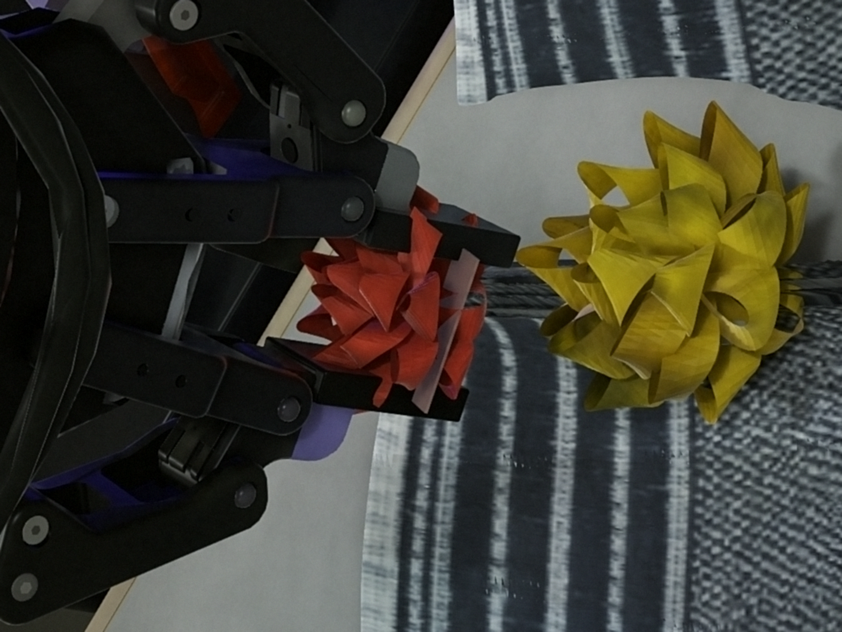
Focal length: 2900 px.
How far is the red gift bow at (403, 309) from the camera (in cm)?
57.7
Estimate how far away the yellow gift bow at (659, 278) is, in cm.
63.7
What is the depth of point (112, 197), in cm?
50.6
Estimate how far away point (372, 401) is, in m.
0.56
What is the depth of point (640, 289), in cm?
64.1
